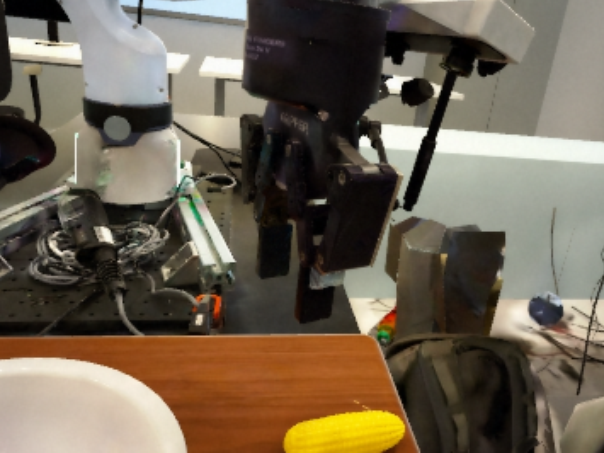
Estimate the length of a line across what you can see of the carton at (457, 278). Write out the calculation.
Physical span: about 31.0 cm
Opposite edges: (391, 278), (501, 278)
Span in the image = 501 - 391 = 110 px
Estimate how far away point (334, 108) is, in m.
0.244
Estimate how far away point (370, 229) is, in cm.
24.6
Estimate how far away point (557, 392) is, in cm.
165.3
